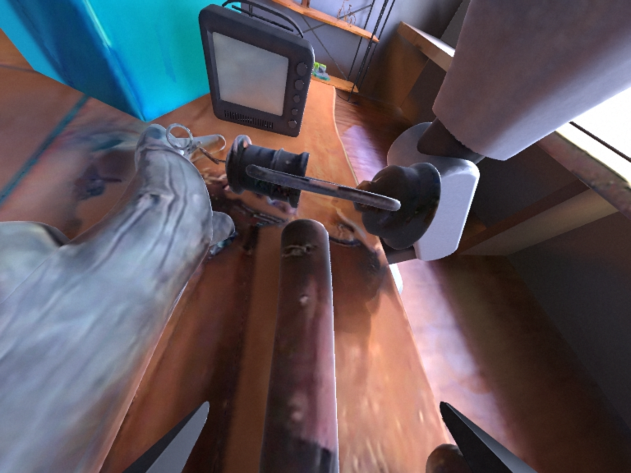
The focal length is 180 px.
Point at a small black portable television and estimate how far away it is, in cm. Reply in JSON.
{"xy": [239, 74], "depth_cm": 33.0}
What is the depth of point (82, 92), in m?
0.325
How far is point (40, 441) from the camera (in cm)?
8.7
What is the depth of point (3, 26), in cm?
27.7
